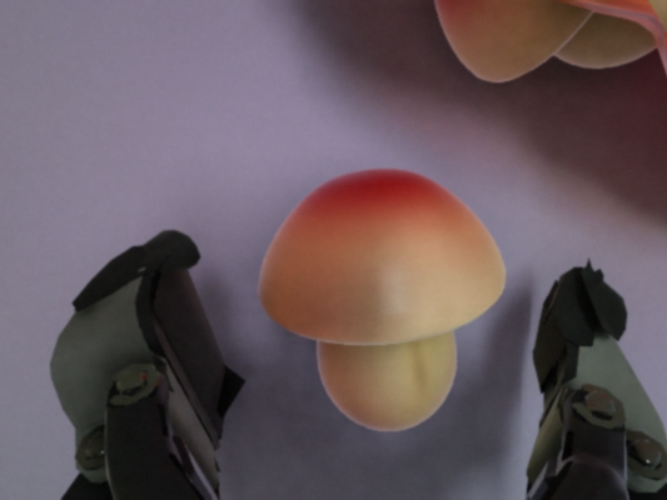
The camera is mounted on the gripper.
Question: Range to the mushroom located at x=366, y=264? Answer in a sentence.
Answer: Measured from the camera, the mushroom located at x=366, y=264 is 8.6 cm away.

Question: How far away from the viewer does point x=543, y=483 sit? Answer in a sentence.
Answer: Point x=543, y=483 is at a depth of 6.3 cm.

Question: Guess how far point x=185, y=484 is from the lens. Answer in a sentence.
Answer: Measured from the camera, point x=185, y=484 is 6.2 cm away.

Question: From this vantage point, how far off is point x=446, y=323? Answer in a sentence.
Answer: In camera coordinates, point x=446, y=323 has a depth of 8.5 cm.

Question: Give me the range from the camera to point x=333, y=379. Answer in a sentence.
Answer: From the viewpoint of this photo, point x=333, y=379 is 11.2 cm away.

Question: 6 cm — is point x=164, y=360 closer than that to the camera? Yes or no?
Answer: no

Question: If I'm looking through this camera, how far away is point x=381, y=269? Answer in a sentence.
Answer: The distance from the camera to point x=381, y=269 comes out to 8.5 cm.

